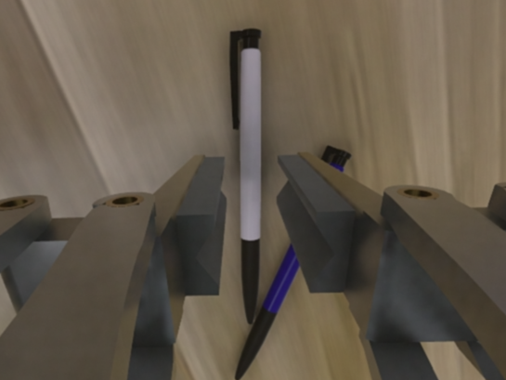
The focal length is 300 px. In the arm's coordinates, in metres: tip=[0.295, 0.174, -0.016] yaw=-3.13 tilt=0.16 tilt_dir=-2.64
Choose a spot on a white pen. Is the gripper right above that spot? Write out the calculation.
White pen: at (251, 58)
Going straight down, the gripper lands at: (241, 171)
Gap right in the image ≈ 0.005 m
Gap up in the image ≈ 0.046 m
Image right, in the arm's axes = (cos(yaw), sin(yaw)) = (cos(-3.13), sin(-3.13)) = (-1.000, -0.012)
Image up, in the arm's axes = (-sin(yaw), cos(yaw)) = (0.012, -1.000)
Move = gap right × image right + gap up × image up = 0.005 × (-1.000, -0.012) + 0.046 × (0.012, -1.000) = (-0.004, -0.046) m
Target = tip + move = (0.295, 0.174) + (-0.004, -0.046) = (0.291, 0.128) m
Distance to move = √((-0.004)² + (-0.046)²) = 0.046 m
Lined up (within 0.02 m)? 0.046 ≥ 0.02, so no
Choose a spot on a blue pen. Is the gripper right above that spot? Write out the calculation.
Blue pen: at (252, 341)
Going straight down, the gripper lands at: (241, 171)
Gap right in the image ≈ 0.004 m
Gap up in the image ≈ -0.095 m
Image right, in the arm's axes = (cos(yaw), sin(yaw)) = (cos(-3.13), sin(-3.13)) = (-1.000, -0.012)
Image up, in the arm's axes = (-sin(yaw), cos(yaw)) = (0.012, -1.000)
Move = gap right × image right + gap up × image up = 0.004 × (-1.000, -0.012) + (-0.095) × (0.012, -1.000) = (-0.005, 0.095) m
Target = tip + move = (0.295, 0.174) + (-0.005, 0.095) = (0.290, 0.269) m
Distance to move = √((-0.005)² + 0.095²) = 0.095 m
Lined up (within 0.02 m)? 0.095 ≥ 0.02, so no
